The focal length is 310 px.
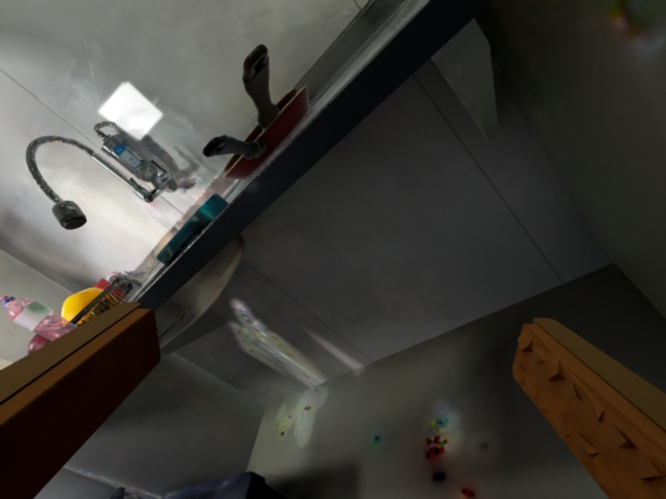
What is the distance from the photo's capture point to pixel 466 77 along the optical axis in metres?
0.284

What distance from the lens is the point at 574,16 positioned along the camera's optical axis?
0.238 m

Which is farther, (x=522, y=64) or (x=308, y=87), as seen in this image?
(x=308, y=87)

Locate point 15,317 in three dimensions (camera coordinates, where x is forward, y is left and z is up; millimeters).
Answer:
(745, 754, -162)

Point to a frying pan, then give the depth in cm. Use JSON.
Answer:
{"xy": [261, 71], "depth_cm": 40.7}

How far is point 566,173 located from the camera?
64.2 cm

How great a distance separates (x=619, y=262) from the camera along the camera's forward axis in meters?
0.743

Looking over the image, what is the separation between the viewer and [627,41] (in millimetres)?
204

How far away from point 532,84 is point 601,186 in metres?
0.184

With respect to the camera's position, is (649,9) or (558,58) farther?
(558,58)

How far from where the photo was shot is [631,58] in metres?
0.210

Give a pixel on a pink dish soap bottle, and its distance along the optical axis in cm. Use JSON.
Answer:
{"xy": [28, 307], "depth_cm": 75.6}

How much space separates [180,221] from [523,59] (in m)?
0.964

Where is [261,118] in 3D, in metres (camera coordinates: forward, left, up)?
(0.506, 0.115, 0.212)

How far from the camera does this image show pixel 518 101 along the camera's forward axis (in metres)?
0.627

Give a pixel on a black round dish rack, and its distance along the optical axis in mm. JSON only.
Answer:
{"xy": [118, 281], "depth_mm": 1049}

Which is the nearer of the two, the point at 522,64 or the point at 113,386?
the point at 113,386

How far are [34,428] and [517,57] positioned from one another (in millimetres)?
578

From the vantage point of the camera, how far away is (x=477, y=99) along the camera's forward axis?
14.32 inches

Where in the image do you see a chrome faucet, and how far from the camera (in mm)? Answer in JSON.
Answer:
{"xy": [132, 164], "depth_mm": 836}

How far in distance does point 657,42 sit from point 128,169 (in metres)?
0.997
